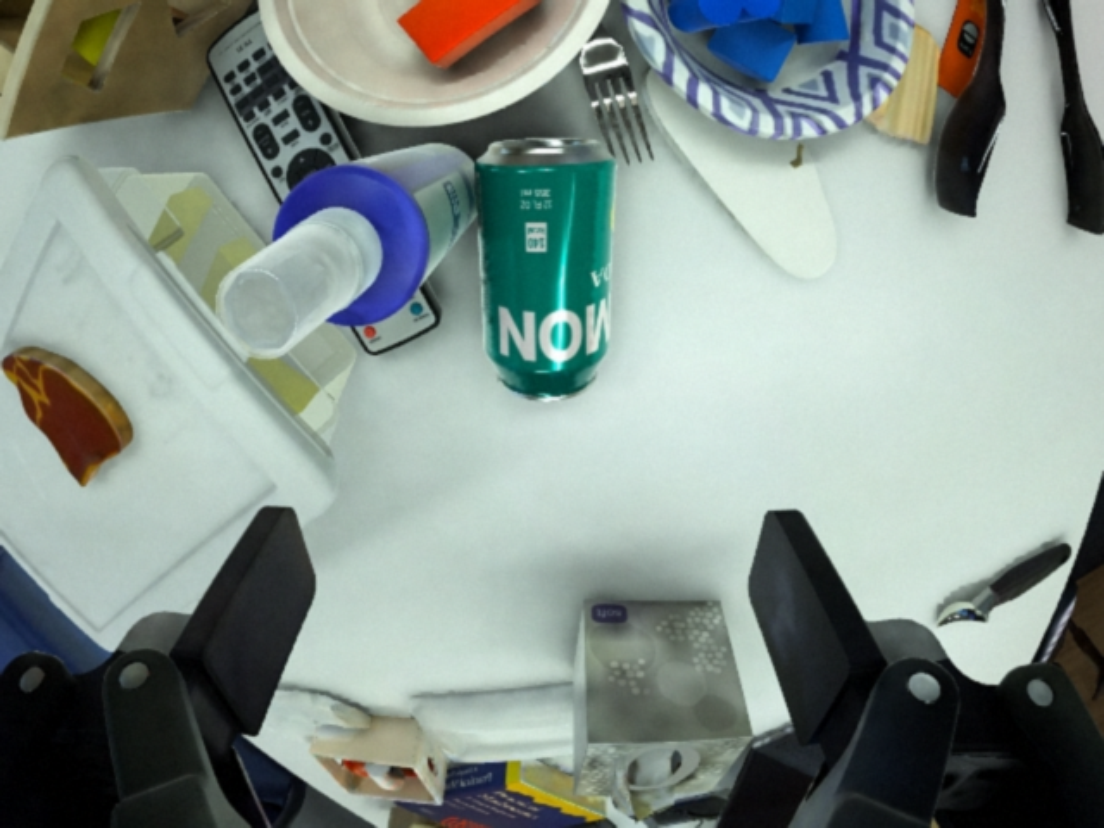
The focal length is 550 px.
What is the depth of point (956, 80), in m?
0.215
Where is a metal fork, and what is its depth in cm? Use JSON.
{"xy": [611, 62], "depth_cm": 23.1}
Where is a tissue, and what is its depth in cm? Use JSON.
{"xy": [639, 775], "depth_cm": 36.8}
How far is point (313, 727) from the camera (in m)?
0.536
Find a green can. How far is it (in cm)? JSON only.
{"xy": [530, 340], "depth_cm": 24.5}
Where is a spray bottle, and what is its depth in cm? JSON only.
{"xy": [368, 204], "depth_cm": 14.1}
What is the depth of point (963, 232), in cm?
26.6
